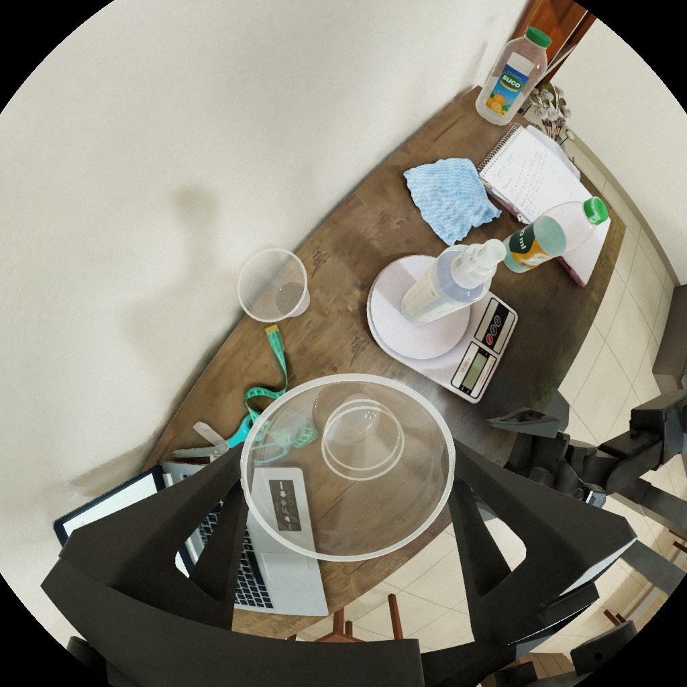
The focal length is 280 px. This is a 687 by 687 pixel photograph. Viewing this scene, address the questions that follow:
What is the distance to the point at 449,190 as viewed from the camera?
0.388m

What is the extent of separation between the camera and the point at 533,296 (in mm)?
395

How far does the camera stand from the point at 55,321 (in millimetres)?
124

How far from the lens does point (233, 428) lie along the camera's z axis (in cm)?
40.1

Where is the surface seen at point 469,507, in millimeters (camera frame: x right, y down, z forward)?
(46, 59, 84)

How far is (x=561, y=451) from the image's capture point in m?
0.233

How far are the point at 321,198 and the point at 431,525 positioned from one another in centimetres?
54.5

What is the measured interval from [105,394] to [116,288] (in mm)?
140

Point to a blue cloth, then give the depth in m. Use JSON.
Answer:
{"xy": [446, 203], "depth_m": 0.380}

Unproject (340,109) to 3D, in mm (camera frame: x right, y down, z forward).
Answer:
(-3, -245, 227)

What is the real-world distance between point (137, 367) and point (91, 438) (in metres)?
0.120

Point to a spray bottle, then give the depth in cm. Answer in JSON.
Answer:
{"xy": [435, 290], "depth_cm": 21.3}

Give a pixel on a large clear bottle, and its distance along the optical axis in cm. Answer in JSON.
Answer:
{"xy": [514, 84], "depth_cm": 27.5}

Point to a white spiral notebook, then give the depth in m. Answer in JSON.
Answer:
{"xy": [521, 185], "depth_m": 0.371}

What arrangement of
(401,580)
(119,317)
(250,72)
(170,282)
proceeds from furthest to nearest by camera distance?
(401,580) > (170,282) > (119,317) > (250,72)

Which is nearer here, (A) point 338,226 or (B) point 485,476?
(B) point 485,476

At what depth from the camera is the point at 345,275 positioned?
400 mm

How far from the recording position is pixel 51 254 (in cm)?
9.7

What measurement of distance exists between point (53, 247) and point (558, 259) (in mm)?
632

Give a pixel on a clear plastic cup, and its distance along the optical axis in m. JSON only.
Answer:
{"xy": [328, 454], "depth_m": 0.182}

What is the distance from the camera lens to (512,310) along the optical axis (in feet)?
1.246
